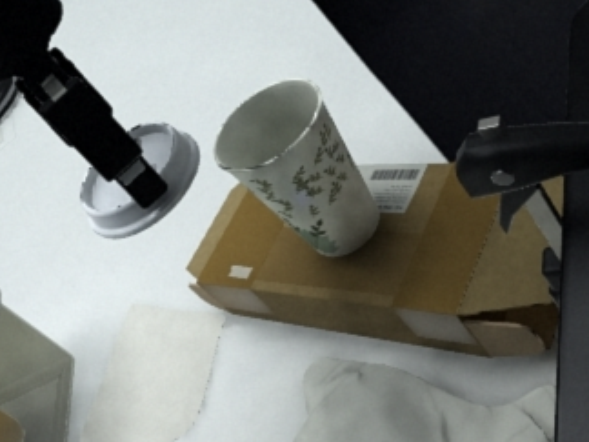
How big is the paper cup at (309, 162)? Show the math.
Real size ≈ 13.1 cm
Endpoints: (241, 103), (377, 220)
Size in pixels = √((377 − 241)² + (220 − 103)²) = 179 px
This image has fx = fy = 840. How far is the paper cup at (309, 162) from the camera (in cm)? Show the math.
Distance = focal length × real size / size in pixels = 840 × 13.1 / 179 = 61.5 cm
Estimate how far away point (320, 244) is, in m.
0.61
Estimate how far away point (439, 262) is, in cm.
55.9
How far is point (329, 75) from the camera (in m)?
0.85
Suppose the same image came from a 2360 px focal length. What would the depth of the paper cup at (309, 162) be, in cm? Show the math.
Distance = focal length × real size / size in pixels = 2360 × 13.1 / 179 = 172.7 cm
